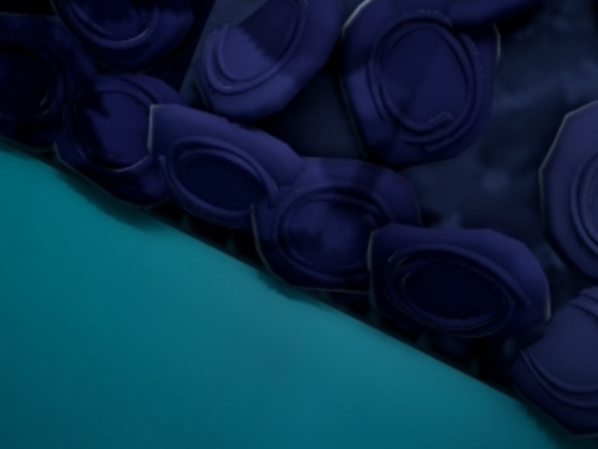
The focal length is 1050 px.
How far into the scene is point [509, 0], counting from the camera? 58.3 cm from the camera.
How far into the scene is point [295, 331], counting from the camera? 67.5 cm from the camera.
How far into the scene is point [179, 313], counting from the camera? 68.3 cm from the camera.
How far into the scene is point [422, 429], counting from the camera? 65.0 cm from the camera.
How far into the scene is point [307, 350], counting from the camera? 67.0 cm from the camera.
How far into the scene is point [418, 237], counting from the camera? 61.2 cm from the camera.
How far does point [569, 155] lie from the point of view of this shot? The camera is 59.0 cm from point [569, 155].
